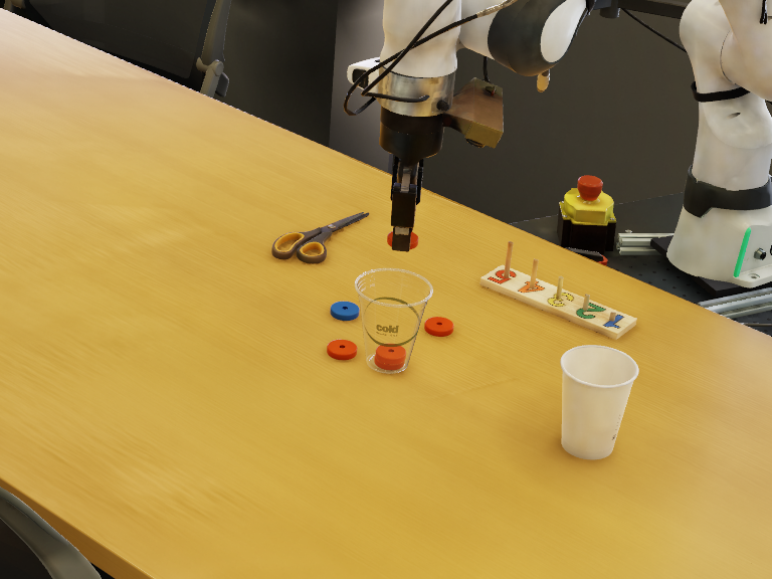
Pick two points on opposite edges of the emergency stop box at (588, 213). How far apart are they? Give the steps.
Actual size ≈ 8.6 cm
Opposite edges: (559, 211), (614, 216)
Size in the image = √((614 − 559)² + (216 − 211)²) = 55 px
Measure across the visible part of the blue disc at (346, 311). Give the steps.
Actual size ≈ 3.9 cm
Opposite edges: (329, 311), (359, 311)
Size in the image = 359 − 329 = 30 px
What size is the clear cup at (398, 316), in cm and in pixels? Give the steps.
Actual size ≈ 12.4 cm
Opposite edges: (391, 268), (406, 368)
Size in the image = √((406 − 391)² + (368 − 268)²) = 101 px
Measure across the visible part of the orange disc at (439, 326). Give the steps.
Actual size ≈ 3.9 cm
Opposite edges: (424, 326), (454, 326)
Size in the image = 454 − 424 = 30 px
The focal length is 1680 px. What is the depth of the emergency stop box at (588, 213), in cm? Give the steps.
Distance from the camera = focal length × actual size ÷ size in the image = 1680 × 8.6 ÷ 55 = 262.7 cm
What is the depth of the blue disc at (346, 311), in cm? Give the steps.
Distance from the camera = focal length × actual size ÷ size in the image = 1680 × 3.9 ÷ 30 = 218.4 cm
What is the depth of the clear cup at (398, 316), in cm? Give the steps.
Distance from the camera = focal length × actual size ÷ size in the image = 1680 × 12.4 ÷ 101 = 206.3 cm
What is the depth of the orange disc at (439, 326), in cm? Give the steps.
Distance from the camera = focal length × actual size ÷ size in the image = 1680 × 3.9 ÷ 30 = 218.4 cm
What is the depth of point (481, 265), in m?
2.33
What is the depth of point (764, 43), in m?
2.25
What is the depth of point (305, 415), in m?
1.97
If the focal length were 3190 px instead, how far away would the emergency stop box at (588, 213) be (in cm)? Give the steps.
Distance from the camera = focal length × actual size ÷ size in the image = 3190 × 8.6 ÷ 55 = 498.8 cm
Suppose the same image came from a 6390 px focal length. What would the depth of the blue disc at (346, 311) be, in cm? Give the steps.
Distance from the camera = focal length × actual size ÷ size in the image = 6390 × 3.9 ÷ 30 = 830.7 cm
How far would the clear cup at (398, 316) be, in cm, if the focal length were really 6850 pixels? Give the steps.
Distance from the camera = focal length × actual size ÷ size in the image = 6850 × 12.4 ÷ 101 = 841.0 cm
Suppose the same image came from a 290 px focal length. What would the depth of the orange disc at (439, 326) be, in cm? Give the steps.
Distance from the camera = focal length × actual size ÷ size in the image = 290 × 3.9 ÷ 30 = 37.7 cm
